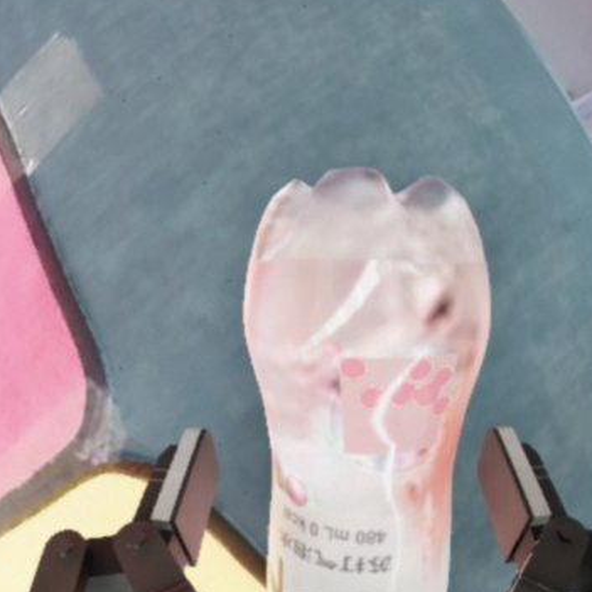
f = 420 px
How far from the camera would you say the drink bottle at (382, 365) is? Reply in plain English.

3 in or so.

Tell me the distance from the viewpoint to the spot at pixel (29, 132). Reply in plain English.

The depth is 6 in.

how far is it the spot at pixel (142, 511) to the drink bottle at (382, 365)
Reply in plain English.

Around 3 in, point to point.

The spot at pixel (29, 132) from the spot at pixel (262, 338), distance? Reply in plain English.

Roughly 6 in.

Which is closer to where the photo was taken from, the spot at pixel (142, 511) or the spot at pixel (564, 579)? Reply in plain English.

Going with the spot at pixel (564, 579).

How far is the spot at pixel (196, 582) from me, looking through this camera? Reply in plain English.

It's 7 in away.

